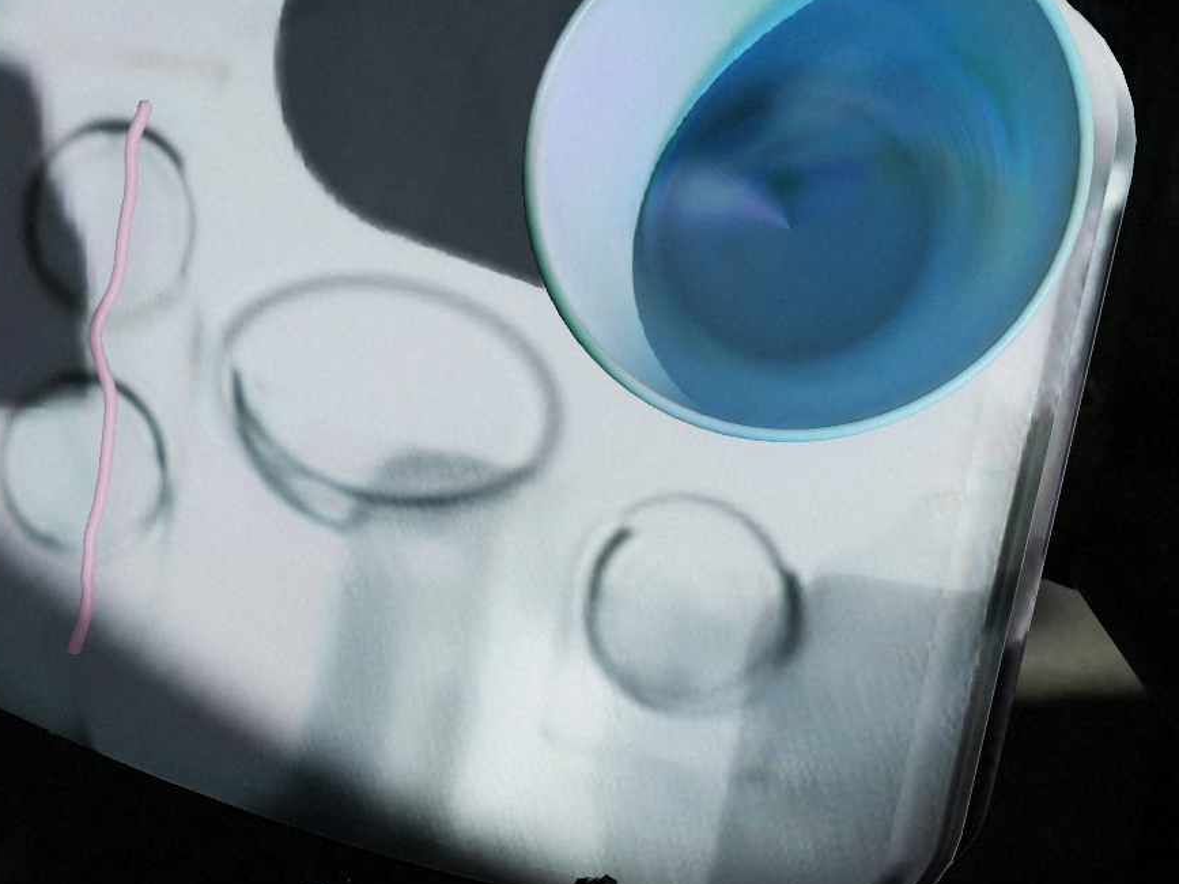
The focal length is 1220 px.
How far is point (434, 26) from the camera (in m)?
0.26
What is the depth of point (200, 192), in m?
0.28
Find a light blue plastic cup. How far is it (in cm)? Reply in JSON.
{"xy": [748, 240], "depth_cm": 24.6}
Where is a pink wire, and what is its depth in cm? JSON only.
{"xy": [124, 212], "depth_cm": 27.8}
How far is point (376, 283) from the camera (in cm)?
27.1
